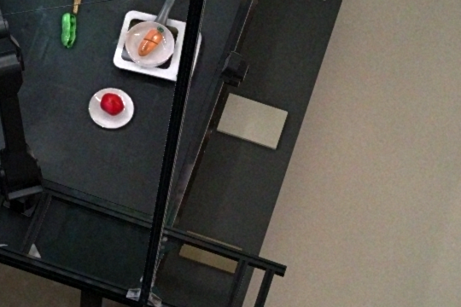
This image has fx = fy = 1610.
required jaw opening for the red toy tomato at (110, 99) (m): 0.05
range to the red toy tomato at (110, 99) (m): 3.52
the off-white rectangular slab at (266, 130) length (m): 0.14
